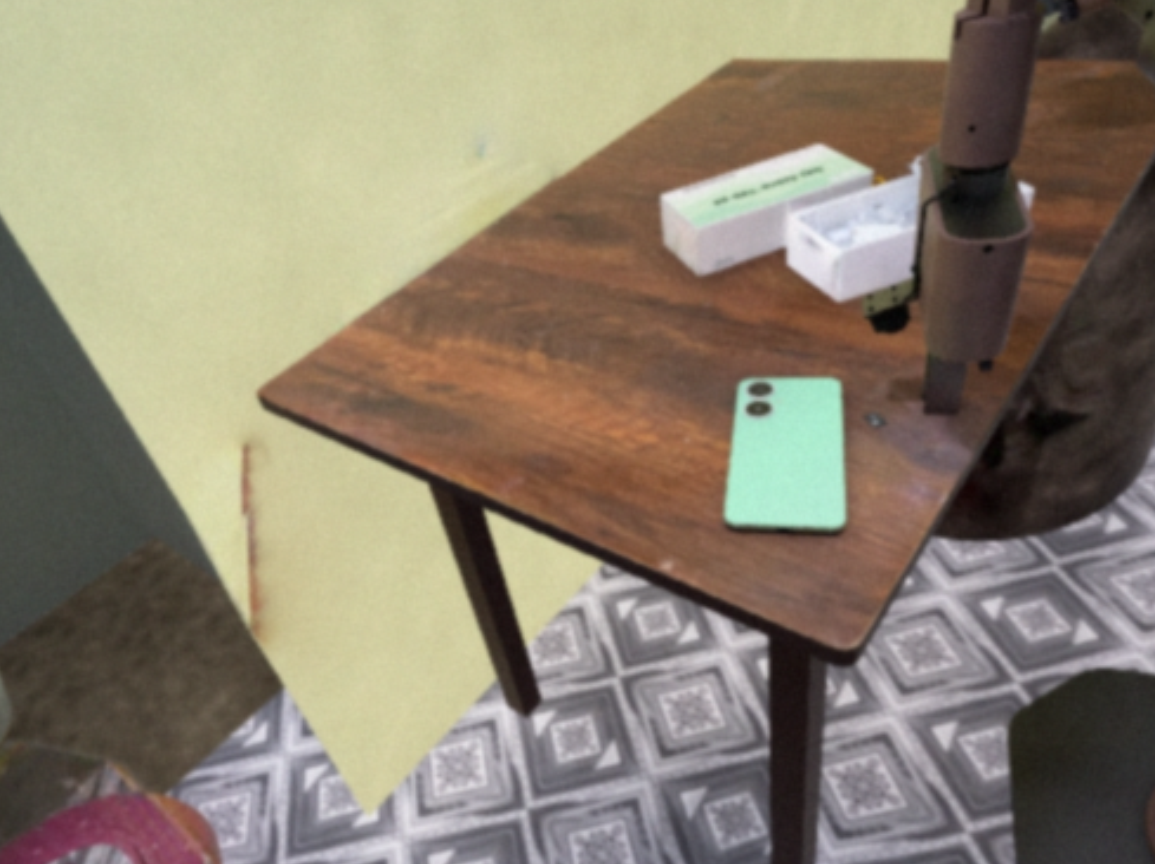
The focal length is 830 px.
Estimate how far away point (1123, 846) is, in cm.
97.7
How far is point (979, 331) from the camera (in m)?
0.50
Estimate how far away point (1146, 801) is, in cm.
100.8
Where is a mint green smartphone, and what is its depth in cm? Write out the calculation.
Pixel: (775, 492)
Edges: (729, 456), (842, 456)
Apparent size = 842 - 729 = 113 px
Actual size ~ 7.7 cm
Distance = focal length * actual size / apparent size = 830 * 7.7 / 113 = 56.6 cm
